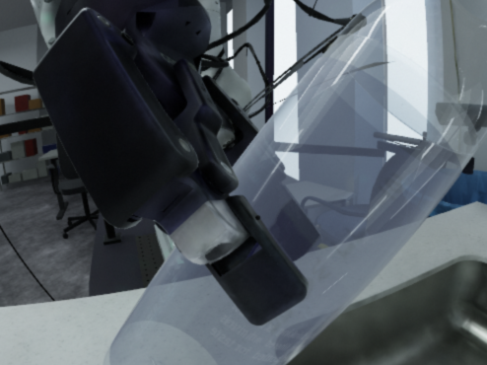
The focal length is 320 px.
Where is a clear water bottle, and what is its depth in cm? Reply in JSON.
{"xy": [382, 74], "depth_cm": 8.8}
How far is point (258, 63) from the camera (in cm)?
62.1
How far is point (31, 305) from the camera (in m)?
0.323
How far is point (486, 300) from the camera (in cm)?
45.7
